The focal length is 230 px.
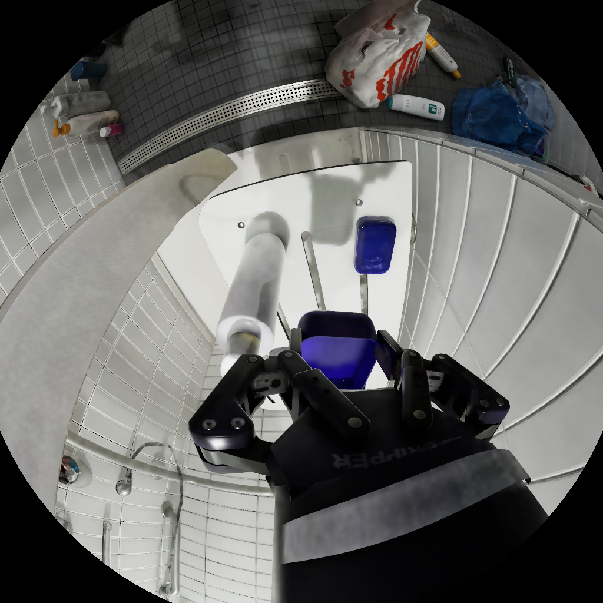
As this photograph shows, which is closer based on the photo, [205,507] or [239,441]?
[239,441]

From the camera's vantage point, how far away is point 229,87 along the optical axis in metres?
0.46

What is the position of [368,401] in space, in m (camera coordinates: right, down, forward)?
(0.028, 0.042, 0.086)

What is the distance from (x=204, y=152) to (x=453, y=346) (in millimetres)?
750

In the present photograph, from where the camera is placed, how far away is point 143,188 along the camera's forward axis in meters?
0.28

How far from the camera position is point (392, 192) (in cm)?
29.2

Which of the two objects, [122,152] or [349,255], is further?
[122,152]

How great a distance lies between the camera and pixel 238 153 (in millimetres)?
636

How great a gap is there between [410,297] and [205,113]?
844 mm

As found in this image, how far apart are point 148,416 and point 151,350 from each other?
275 mm

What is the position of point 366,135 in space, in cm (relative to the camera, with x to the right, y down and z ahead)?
(19.2, -49.0, 52.4)

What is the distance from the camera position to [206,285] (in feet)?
3.46

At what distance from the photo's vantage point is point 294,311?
0.47m

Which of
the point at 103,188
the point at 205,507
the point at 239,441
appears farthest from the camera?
the point at 205,507

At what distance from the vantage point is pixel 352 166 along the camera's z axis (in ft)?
0.89

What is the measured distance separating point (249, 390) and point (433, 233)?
0.36m

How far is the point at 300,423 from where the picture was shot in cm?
7.4
